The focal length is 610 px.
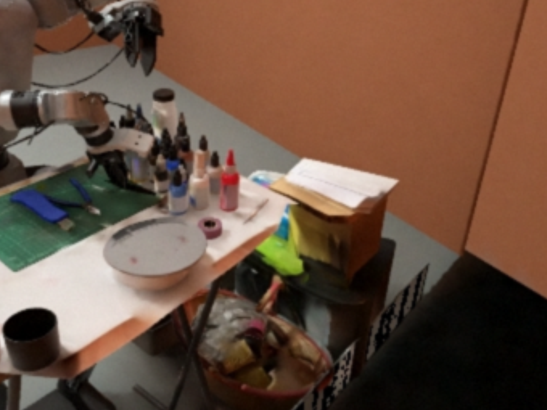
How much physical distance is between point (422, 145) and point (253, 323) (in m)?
1.015

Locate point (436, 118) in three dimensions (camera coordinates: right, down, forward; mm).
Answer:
(602, -319, 2222)

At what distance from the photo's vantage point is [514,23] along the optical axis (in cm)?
186.7

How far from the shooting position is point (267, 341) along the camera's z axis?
1.696 metres

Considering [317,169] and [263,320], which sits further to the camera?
[263,320]

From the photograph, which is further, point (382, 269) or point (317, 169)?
point (382, 269)

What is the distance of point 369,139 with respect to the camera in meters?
2.531

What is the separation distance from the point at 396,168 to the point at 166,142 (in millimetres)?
1423

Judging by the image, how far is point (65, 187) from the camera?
3.962 feet

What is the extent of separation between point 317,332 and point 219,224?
0.724 meters

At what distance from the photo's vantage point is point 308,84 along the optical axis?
8.950ft

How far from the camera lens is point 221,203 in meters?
1.168

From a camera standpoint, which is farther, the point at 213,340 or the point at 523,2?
the point at 523,2

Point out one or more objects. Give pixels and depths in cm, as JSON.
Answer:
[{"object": "blue utility knife", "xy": [34, 205], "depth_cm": 112.3}, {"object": "green cutting mat", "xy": [13, 246], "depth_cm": 104.3}, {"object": "black cup", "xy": [37, 335], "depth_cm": 87.5}]

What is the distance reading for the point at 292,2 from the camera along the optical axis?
2.644 m

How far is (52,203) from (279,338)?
2.546ft

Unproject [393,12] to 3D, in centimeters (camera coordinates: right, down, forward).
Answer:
(44.6, -71.7, 222.5)

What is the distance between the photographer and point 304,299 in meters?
1.687
